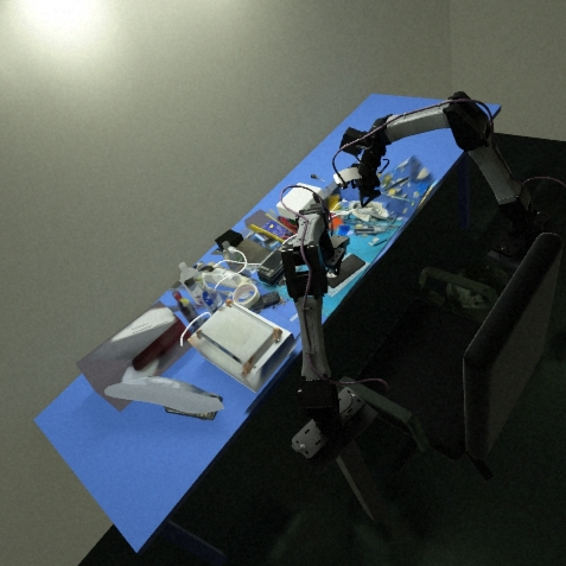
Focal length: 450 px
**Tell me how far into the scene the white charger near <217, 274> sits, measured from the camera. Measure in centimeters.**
157 centimeters

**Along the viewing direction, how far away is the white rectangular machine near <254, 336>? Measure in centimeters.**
129 centimeters

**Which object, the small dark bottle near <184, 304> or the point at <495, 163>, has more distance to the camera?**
the small dark bottle near <184, 304>

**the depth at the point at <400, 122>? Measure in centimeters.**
122 centimeters

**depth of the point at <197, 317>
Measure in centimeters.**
145 centimeters

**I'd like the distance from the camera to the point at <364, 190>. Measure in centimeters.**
141 centimeters

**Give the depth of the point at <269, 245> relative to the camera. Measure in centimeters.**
164 centimeters

